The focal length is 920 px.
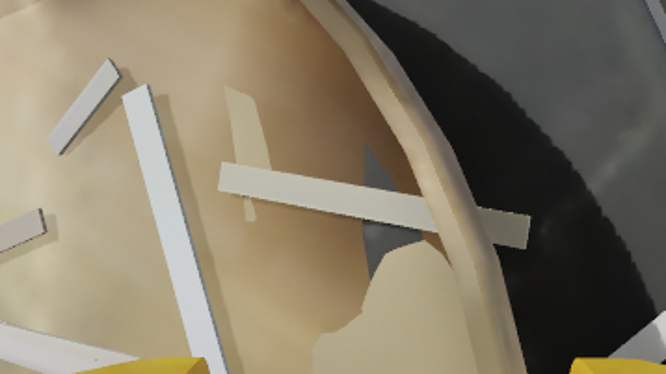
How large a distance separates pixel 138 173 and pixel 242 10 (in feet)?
0.097

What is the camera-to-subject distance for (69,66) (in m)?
0.146

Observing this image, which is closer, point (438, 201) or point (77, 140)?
point (438, 201)

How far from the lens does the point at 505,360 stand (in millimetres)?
85

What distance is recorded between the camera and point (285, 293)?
5.00 inches

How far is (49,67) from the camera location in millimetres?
147

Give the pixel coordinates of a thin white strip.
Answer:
(140, 106)

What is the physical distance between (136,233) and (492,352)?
7.0cm

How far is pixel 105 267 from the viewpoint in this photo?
141mm

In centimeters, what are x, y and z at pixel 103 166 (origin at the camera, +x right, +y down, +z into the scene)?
(-3.5, -0.3, 14.2)

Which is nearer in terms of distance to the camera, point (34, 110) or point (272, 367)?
point (272, 367)

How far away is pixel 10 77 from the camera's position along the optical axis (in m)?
0.151

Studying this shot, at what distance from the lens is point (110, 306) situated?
0.141m

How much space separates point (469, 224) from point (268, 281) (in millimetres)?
47

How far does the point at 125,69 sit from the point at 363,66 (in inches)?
2.36

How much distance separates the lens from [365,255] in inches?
4.79

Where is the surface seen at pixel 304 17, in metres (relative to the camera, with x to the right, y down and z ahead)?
(-0.004, -0.023, 0.123)
